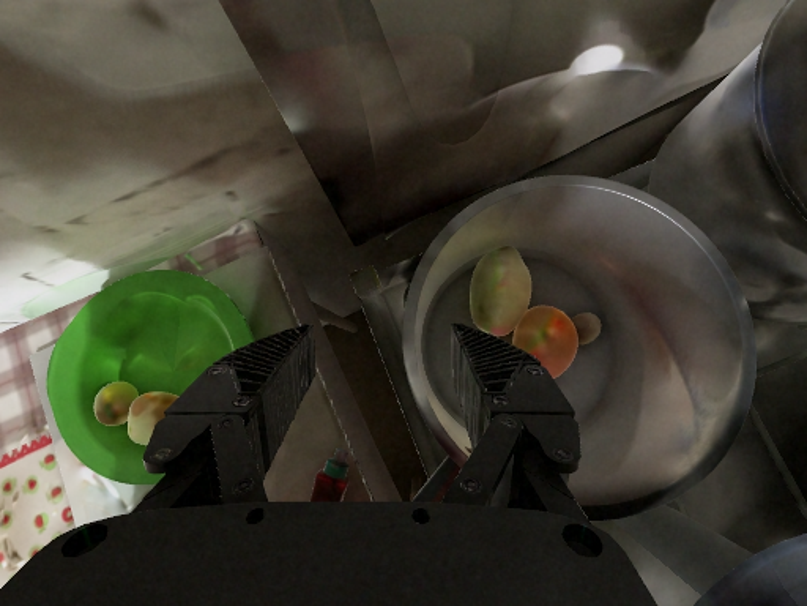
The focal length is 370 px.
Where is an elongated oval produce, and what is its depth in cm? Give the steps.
Position in the image: (503, 267)
Edge pixels: (469, 291), (531, 291)
Size in the image = 531 − 469 = 62 px
True size ≈ 4.7 cm
Depth = focal length × true size ÷ size in the image = 370 × 4.7 ÷ 62 = 28.0 cm
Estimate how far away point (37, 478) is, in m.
0.39
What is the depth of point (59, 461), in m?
0.39
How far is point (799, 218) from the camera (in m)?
0.21
